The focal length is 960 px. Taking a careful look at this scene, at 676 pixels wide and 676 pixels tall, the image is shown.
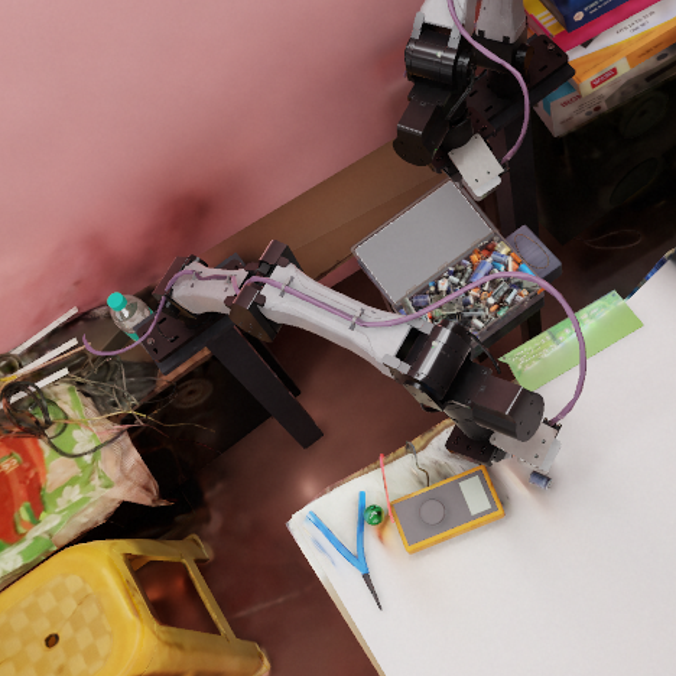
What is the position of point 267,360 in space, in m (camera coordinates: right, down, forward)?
(-0.147, 0.048, 2.016)

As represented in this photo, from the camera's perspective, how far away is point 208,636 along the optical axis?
6.083 ft

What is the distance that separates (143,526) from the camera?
7.195 feet

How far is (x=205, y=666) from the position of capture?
1.817m

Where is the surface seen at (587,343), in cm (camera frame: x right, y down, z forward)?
(33.6, 0.7, 128.1)

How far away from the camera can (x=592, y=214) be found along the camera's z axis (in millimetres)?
2155

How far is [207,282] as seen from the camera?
1.294 meters

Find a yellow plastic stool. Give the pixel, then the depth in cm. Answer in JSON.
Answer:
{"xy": [96, 640], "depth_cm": 167.4}

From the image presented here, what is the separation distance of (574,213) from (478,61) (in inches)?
28.48

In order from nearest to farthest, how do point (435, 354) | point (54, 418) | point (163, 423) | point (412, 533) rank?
point (435, 354) → point (412, 533) → point (54, 418) → point (163, 423)

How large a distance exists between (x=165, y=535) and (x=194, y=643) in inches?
16.85

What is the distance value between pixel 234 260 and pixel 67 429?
1.757 feet

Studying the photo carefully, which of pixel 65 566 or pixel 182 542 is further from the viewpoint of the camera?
pixel 182 542

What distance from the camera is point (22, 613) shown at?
172.7 centimetres

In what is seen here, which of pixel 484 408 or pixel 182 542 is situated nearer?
pixel 484 408

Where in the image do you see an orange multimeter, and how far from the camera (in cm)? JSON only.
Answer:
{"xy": [425, 520], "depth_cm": 120.8}

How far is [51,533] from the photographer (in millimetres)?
1784

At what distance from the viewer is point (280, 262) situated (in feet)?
3.647

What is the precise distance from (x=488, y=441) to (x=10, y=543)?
1.048m
